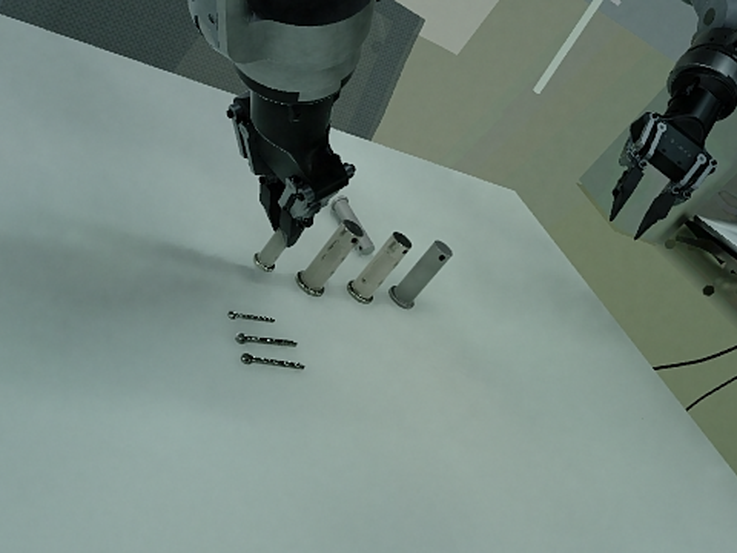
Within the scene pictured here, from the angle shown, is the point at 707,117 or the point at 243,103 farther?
the point at 707,117

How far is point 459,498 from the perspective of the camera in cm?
60.4

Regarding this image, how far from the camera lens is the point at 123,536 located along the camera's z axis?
417mm

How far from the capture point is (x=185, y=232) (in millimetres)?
641

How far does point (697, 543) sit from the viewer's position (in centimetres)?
76.8

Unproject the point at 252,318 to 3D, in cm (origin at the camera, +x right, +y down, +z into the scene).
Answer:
(-8.2, 3.0, 60.9)

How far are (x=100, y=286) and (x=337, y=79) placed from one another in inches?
8.21

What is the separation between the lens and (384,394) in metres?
0.644

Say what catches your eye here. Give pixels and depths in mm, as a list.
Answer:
- thick pin (418, 277): 745 mm
- silver metal pin (278, 246): 634 mm

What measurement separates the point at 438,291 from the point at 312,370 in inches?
9.77

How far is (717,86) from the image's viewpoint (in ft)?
2.886

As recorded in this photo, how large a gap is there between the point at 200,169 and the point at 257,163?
17.2 cm

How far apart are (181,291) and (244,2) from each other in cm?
24.9

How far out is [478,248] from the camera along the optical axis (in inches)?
38.21

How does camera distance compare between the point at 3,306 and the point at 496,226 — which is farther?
the point at 496,226

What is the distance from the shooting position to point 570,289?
3.450 feet

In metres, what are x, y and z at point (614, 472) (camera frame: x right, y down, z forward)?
(0.221, 0.176, 0.772)

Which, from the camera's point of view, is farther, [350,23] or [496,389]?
[496,389]
